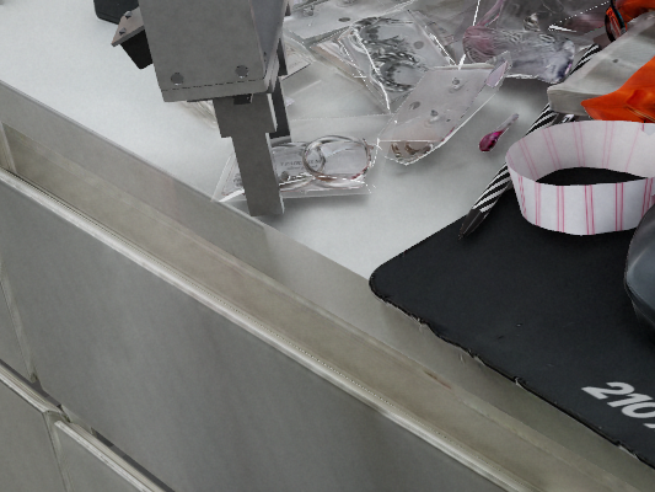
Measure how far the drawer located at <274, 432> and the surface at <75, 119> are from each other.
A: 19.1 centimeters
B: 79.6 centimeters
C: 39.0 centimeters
A

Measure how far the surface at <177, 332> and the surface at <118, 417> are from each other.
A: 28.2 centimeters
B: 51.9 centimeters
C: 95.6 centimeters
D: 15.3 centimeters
D

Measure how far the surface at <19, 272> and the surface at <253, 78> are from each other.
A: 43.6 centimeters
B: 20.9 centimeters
A

